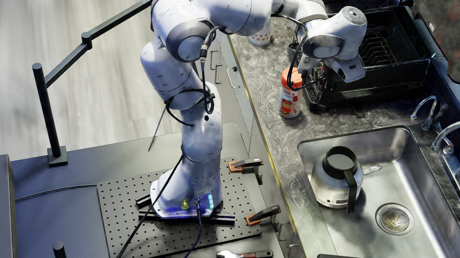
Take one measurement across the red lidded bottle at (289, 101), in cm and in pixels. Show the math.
True size ≈ 7.2 cm
Edges: (279, 100), (301, 104)
Size in pixels = √((301 - 279)² + (104 - 100)²) = 22 px
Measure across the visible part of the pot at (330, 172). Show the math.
True size ≈ 20.2 cm
Edges: (328, 207), (345, 146)
Size in pixels = √((345 - 328)² + (207 - 146)²) = 63 px
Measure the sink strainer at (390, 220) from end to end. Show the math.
True size ≈ 8.7 cm
Edges: (380, 220), (407, 220)
Size in pixels = 407 - 380 = 27 px
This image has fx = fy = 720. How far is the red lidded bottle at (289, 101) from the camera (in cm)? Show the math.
Depth = focal length · true size / size in pixels = 720 · 7.2 / 22 = 235.6 cm
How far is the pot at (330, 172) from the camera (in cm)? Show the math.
Depth = focal length · true size / size in pixels = 720 · 20.2 / 63 = 230.9 cm
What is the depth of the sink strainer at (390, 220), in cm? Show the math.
Depth = focal length · true size / size in pixels = 720 · 8.7 / 27 = 232.0 cm
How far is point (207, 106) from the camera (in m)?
1.933
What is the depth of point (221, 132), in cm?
192.2
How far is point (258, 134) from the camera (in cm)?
245.7
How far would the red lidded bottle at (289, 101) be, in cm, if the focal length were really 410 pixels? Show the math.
Depth = focal length · true size / size in pixels = 410 · 7.2 / 22 = 134.2 cm
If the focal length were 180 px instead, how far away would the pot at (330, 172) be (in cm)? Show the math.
Depth = focal length · true size / size in pixels = 180 · 20.2 / 63 = 57.7 cm
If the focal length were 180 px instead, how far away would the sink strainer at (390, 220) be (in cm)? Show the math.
Depth = focal length · true size / size in pixels = 180 · 8.7 / 27 = 58.0 cm
